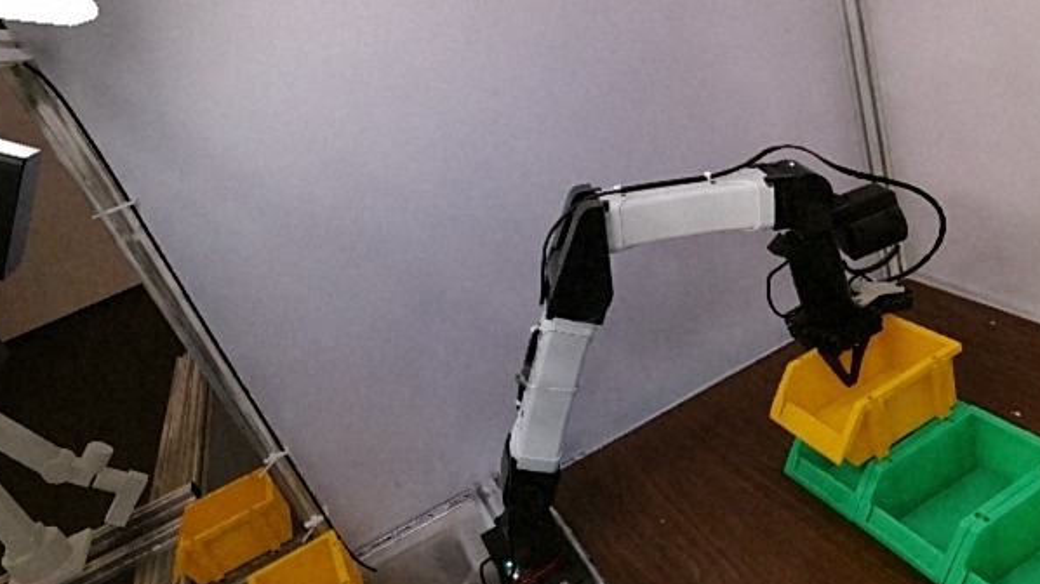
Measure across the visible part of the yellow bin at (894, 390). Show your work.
Physical size ~ 19.4 cm
Edges: (796, 434), (953, 340)
Size in the image = sqrt((953 - 796)**2 + (434 - 340)**2) = 183 px
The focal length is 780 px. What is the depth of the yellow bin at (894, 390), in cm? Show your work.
Depth = focal length * physical size / size in the image = 780 * 19.4 / 183 = 82.7 cm
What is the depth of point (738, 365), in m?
1.318
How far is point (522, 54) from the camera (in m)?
1.020
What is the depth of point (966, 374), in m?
1.044
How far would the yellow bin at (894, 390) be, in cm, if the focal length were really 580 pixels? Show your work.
Depth = focal length * physical size / size in the image = 580 * 19.4 / 183 = 61.5 cm
